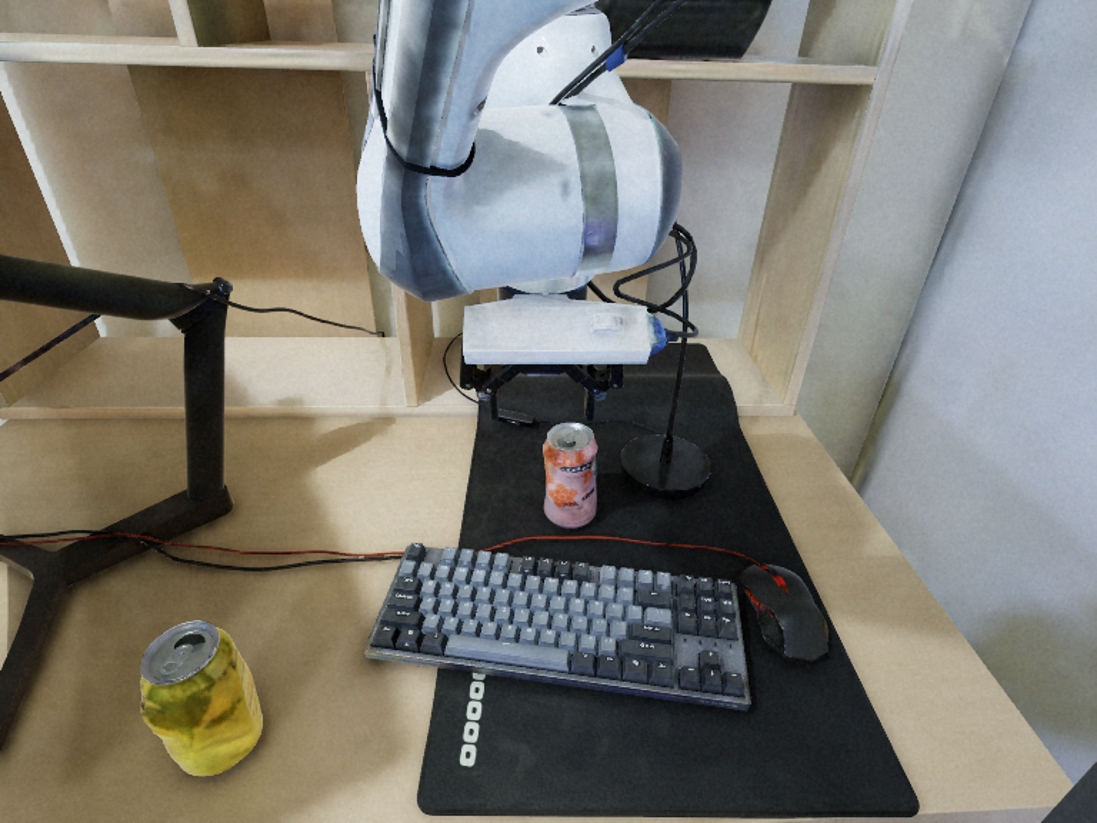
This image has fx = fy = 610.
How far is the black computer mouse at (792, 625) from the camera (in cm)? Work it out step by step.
Actual size ≈ 10.9 cm
Edges: (768, 564), (809, 665)
Size in the image = √((809 - 768)² + (665 - 564)²) = 109 px
Depth = focal length · actual size / size in the image = 610 · 10.9 / 109 = 61.0 cm
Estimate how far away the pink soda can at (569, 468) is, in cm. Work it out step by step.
Actual size ≈ 12.7 cm
Edges: (569, 422), (569, 528)
Size in the image = 528 - 422 = 106 px
Depth = focal length · actual size / size in the image = 610 · 12.7 / 106 = 73.1 cm
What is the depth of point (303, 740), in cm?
52.1
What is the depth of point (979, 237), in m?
1.03
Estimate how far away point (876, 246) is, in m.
1.12
